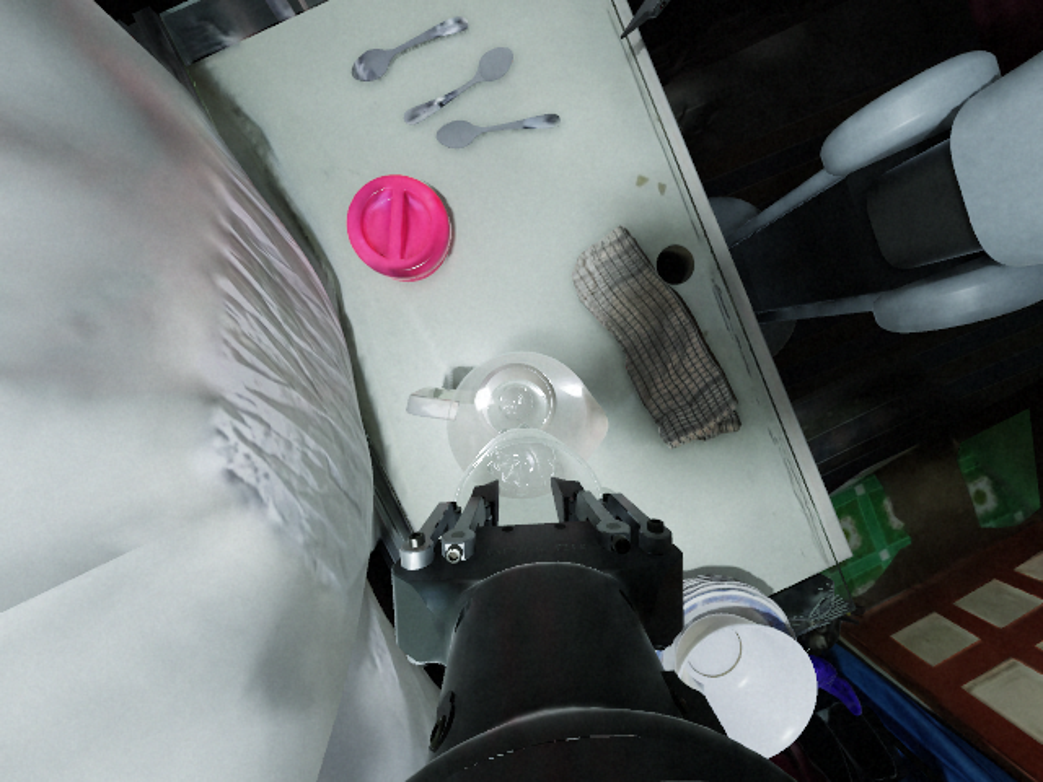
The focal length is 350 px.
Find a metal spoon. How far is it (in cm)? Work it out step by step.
Pixel: (370, 64)
Edges: (352, 76), (458, 16)
Apparent size = √((458 - 352)² + (76 - 16)²) = 122 px
True size ≈ 17.4 cm
Distance from the camera = focal length · true size / apparent size = 350 · 17.4 / 122 = 49.9 cm
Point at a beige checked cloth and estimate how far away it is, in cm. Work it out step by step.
Pixel: (657, 318)
Edges: (597, 241), (713, 438)
Apparent size = √((713 - 597)² + (438 - 241)²) = 229 px
True size ≈ 35.3 cm
Distance from the camera = focal length · true size / apparent size = 350 · 35.3 / 229 = 54.0 cm
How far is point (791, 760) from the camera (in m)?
0.90
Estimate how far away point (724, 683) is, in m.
0.52
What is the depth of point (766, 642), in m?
0.50
